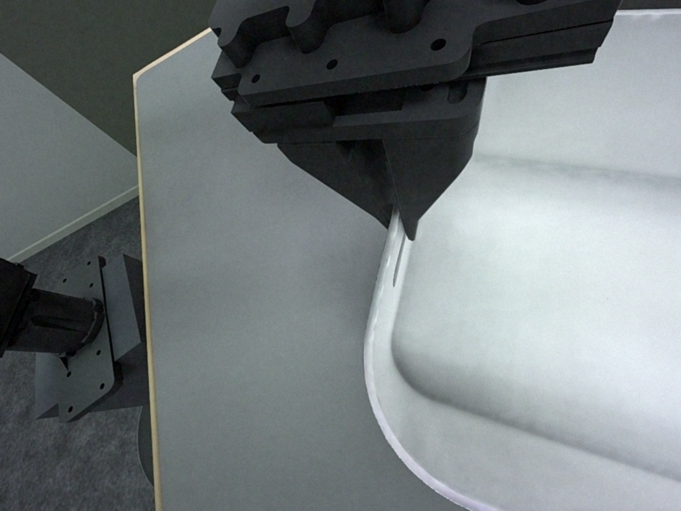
From the viewpoint of this photo, the surface at (65, 34) is 0.717 meters away.
Measured in 3D, the distance from the surface at (65, 34) to the surface at (459, 215) is 1.151 meters.
The segment joining the surface at (154, 20) and the surface at (231, 116) has a length of 0.701 meters.
Seen from the camera, the surface at (231, 116) lies at a depth of 0.410 meters.
